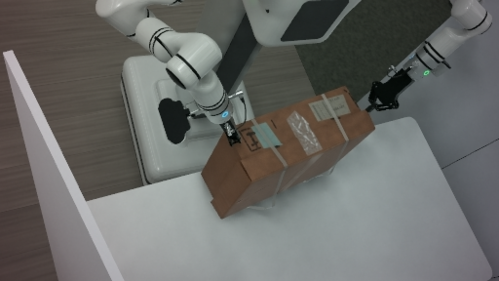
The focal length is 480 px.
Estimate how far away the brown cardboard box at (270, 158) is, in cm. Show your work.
Real span: about 47.3 cm
Opposite edges: (208, 188), (367, 112)
Span in the image = sqrt((367 - 208)^2 + (188 - 112)^2) = 176 px
Distance = focal length * real span / span in the image = 480 * 47.3 / 176 = 129.0 cm
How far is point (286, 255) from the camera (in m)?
1.35
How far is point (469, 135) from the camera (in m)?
1.60
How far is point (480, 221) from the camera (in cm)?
159.6
